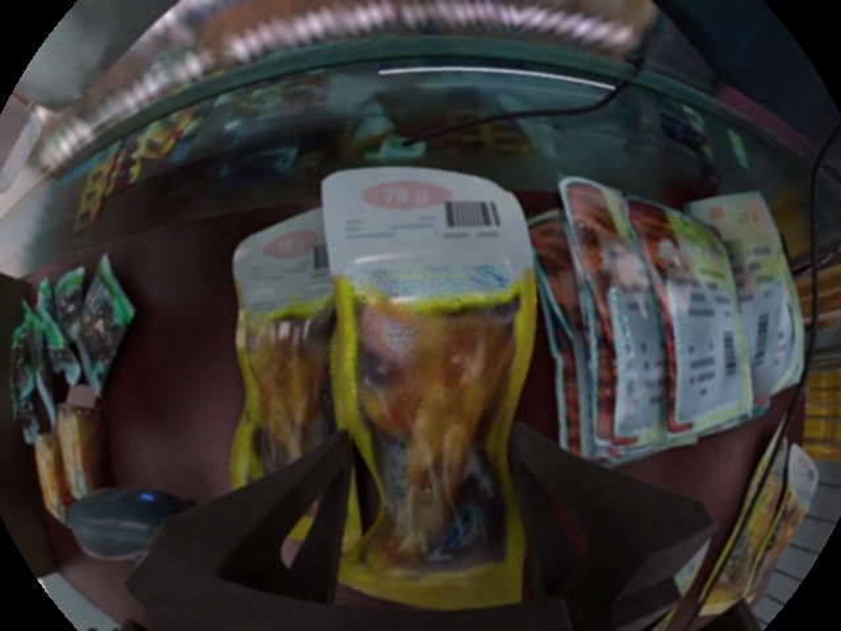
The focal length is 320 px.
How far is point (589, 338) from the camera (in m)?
0.14
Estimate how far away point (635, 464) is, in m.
0.14
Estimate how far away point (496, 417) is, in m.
0.11
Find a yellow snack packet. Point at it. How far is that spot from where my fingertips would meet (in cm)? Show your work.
Where the fingertips would meet: at (431, 441), depth ≈ 11.1 cm
Yellow snack packet: at (469, 329), depth ≈ 10.3 cm
Ahead = object depth - fingertip depth = 10.3 - 11.1 = -0.8 cm
Right of the fingertips ≈ 1.2 cm
Down from the fingertips ≈ -4.1 cm
Distance = sqrt(ahead^2 + right^2 + down^2) = sqrt((-0.8)^2 + 1.2^2 + (-4.1)^2) = 4.3 cm
